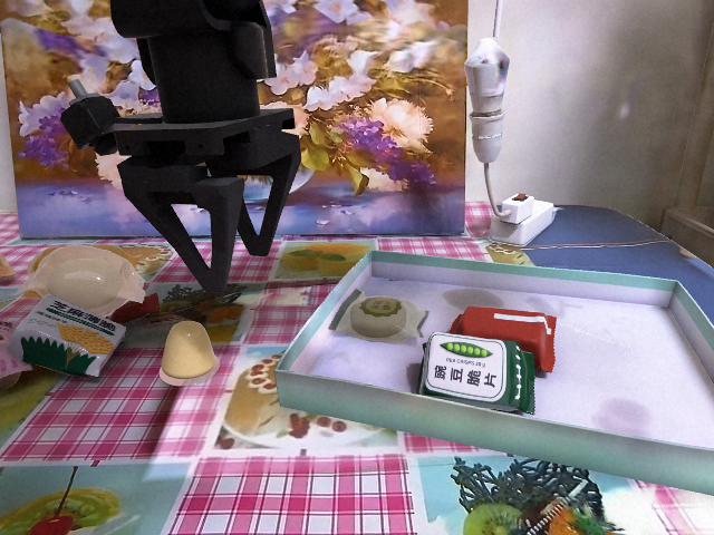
How far does the camera sit from the white cracker pack at pixel (52, 330)? Answer in a sentence.
The estimated depth of the white cracker pack at pixel (52, 330) from the camera is 36.2 cm.
Which object, the yellow jelly cup at pixel (190, 365) or the translucent snack packet at pixel (77, 265), has more distance to the camera? Answer in a sentence.
As for the yellow jelly cup at pixel (190, 365) and the translucent snack packet at pixel (77, 265), the farther away is the translucent snack packet.
For the pale green cookie pack at pixel (356, 318) and the spot at pixel (517, 107), whose distance to the camera is larger? Answer in a sentence.
Between the spot at pixel (517, 107) and the pale green cookie pack at pixel (356, 318), the one that lies farther from the camera is the spot at pixel (517, 107).
Determine the distance from the pale green cookie pack at pixel (356, 318) to the yellow jelly cup at pixel (190, 365). Answer in a sentence.
The yellow jelly cup at pixel (190, 365) lies at a distance from the pale green cookie pack at pixel (356, 318) of about 13.5 cm.
